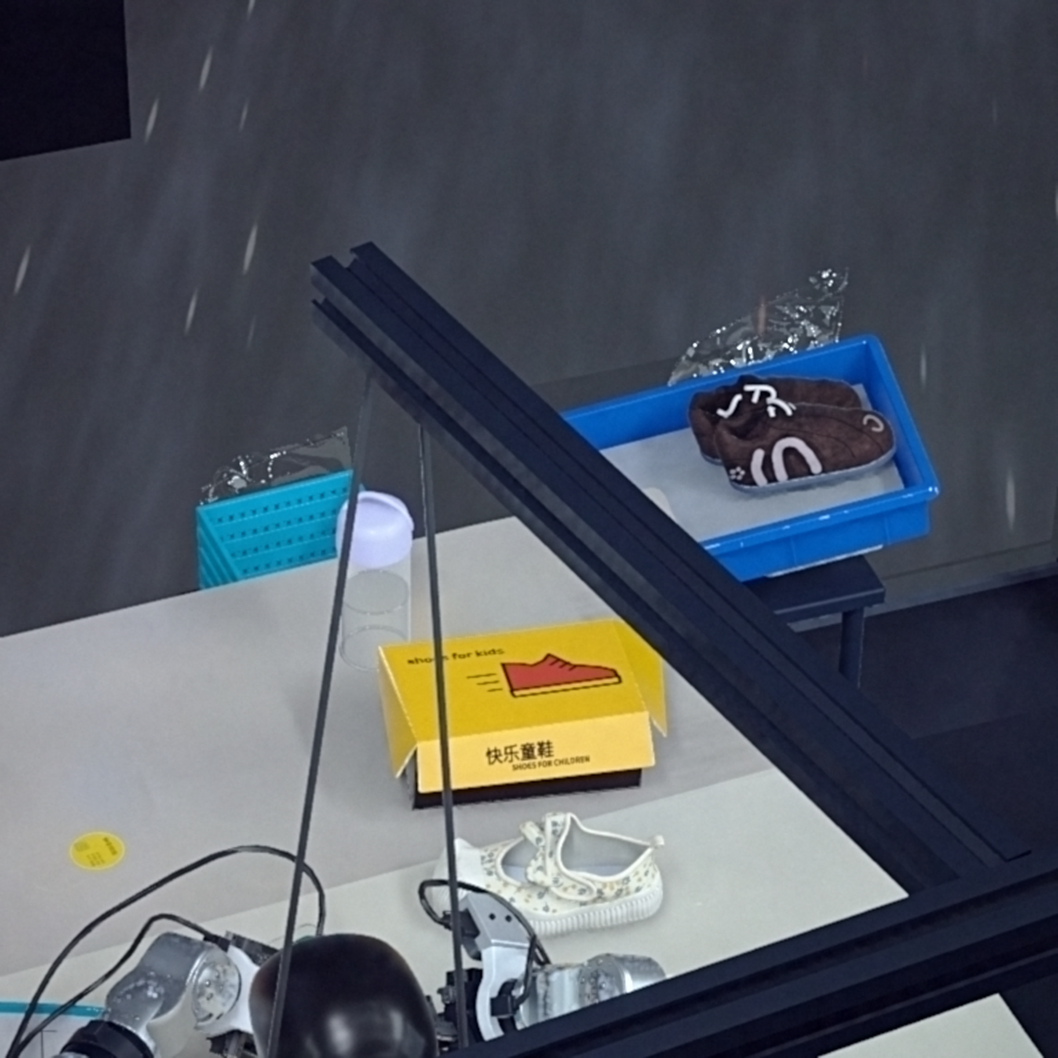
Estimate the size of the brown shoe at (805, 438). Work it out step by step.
Actual span ≈ 16.5 cm
Endpoints: (719, 455), (889, 423)
Apparent span = sqrt((889 - 719)^2 + (455 - 423)^2) = 173 px
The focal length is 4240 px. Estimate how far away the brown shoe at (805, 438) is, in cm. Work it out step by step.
Depth = focal length * actual span / apparent span = 4240 * 16.5 / 173 = 404.4 cm
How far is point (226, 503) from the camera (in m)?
3.913
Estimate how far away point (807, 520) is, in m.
3.939
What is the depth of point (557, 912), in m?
3.375
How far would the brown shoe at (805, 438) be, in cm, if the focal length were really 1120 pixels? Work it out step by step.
Depth = focal length * actual span / apparent span = 1120 * 16.5 / 173 = 106.8 cm
